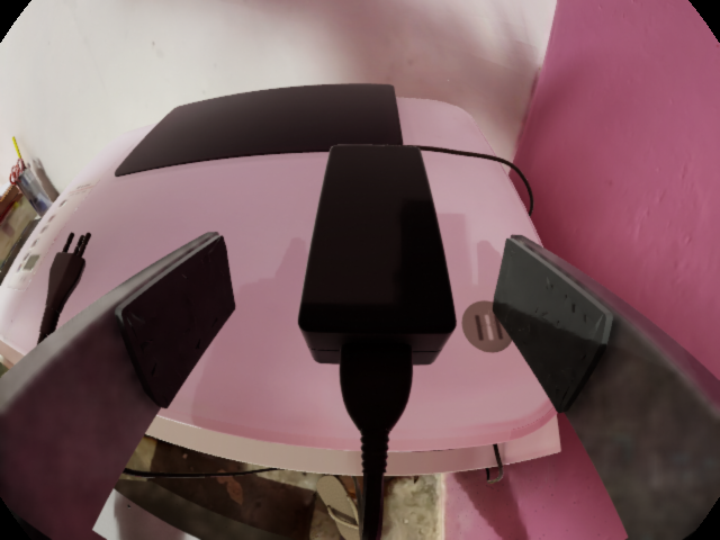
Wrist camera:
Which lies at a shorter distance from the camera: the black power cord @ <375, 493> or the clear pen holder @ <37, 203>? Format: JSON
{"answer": "black power cord"}
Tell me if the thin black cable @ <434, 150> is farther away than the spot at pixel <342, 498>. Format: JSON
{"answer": false}
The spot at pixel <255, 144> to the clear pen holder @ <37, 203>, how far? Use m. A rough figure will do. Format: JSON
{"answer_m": 0.75}
